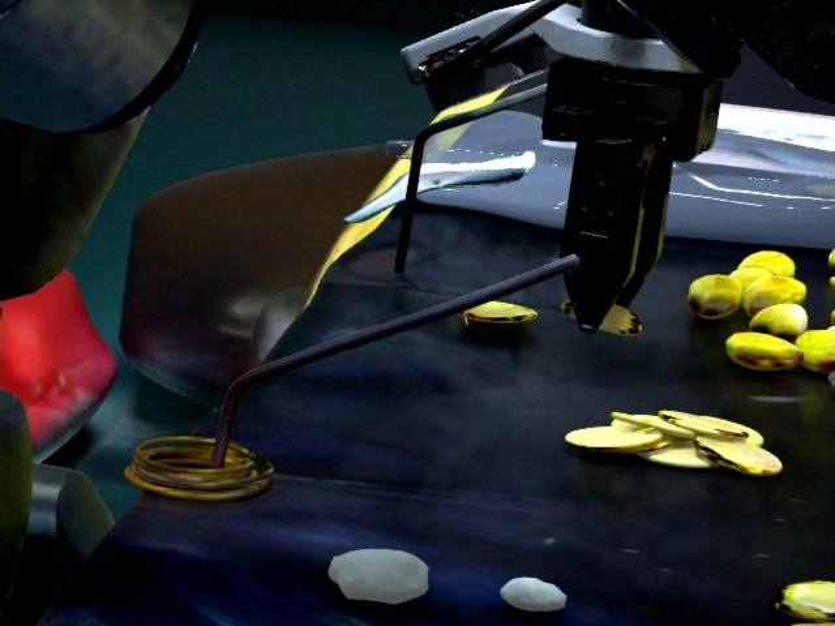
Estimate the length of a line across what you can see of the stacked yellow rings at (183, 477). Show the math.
Actual size ≈ 4.8 cm
Edge pixels: (125, 476), (268, 479)
Apparent size = √((268 - 125)² + (479 - 476)²) = 143 px
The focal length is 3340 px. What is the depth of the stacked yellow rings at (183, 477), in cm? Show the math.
Depth = focal length × actual size / apparent size = 3340 × 4.8 / 143 = 112.1 cm
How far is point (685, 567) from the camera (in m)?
1.07
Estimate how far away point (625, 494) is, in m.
1.15
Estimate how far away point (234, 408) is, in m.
1.12
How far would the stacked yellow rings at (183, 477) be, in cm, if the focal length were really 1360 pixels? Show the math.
Depth = focal length × actual size / apparent size = 1360 × 4.8 / 143 = 45.7 cm
